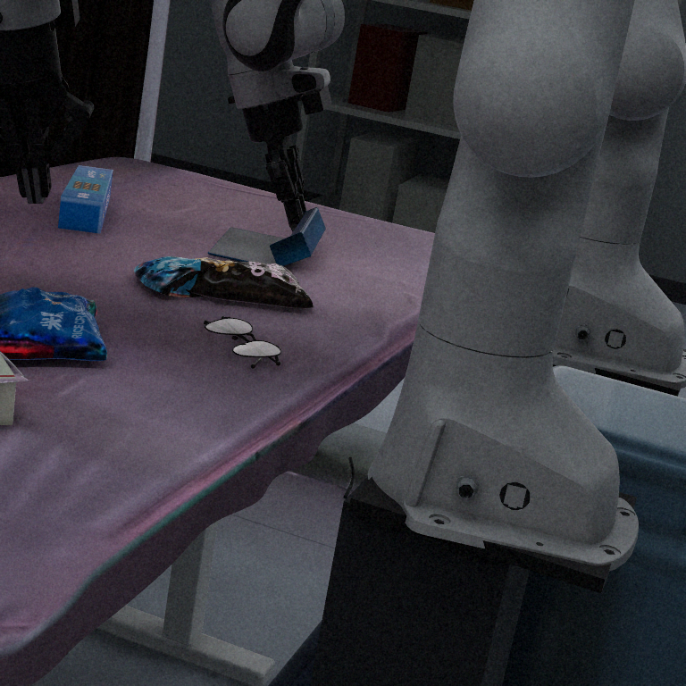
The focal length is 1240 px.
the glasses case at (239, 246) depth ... 5.4 feet
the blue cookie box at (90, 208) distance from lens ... 5.3 feet
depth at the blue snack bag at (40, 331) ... 3.8 feet
